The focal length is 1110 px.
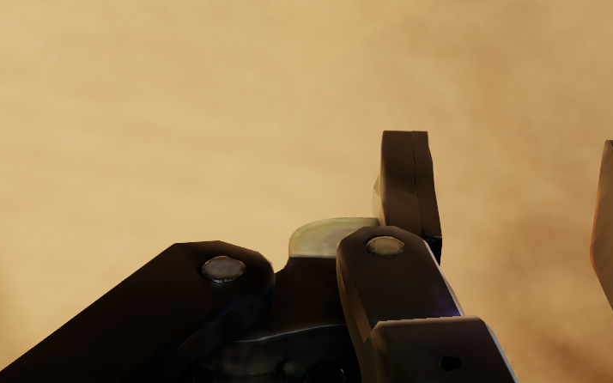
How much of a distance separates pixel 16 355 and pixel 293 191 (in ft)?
0.409

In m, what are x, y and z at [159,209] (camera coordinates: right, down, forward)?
(-0.049, 0.006, 0.371)

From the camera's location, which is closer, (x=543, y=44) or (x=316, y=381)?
(x=316, y=381)

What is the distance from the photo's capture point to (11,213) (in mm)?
380

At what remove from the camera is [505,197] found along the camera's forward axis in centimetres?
35.0

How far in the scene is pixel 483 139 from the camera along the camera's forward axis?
34.3 centimetres

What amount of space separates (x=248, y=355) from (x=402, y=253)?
0.067ft

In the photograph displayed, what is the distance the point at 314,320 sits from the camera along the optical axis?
4.80 inches

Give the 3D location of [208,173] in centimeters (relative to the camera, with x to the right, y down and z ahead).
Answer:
(-3.2, -0.6, 36.3)

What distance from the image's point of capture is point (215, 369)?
0.120 m

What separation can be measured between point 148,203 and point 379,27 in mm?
99

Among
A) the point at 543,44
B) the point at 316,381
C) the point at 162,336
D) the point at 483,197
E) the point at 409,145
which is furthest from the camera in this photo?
the point at 483,197

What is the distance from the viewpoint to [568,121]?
0.336 meters

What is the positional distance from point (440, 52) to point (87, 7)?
0.359 feet

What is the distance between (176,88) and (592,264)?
20.2cm

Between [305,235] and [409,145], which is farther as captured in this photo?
[409,145]

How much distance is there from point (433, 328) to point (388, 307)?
0.037ft

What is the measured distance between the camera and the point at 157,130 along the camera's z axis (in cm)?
35.8

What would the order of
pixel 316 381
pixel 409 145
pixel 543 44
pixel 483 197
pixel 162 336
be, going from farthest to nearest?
pixel 483 197, pixel 543 44, pixel 409 145, pixel 316 381, pixel 162 336

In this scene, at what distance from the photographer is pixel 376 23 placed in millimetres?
332

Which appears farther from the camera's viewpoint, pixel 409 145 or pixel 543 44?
pixel 543 44

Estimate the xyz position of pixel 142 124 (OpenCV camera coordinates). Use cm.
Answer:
(-5.3, -2.1, 35.9)

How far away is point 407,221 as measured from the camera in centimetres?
13.8
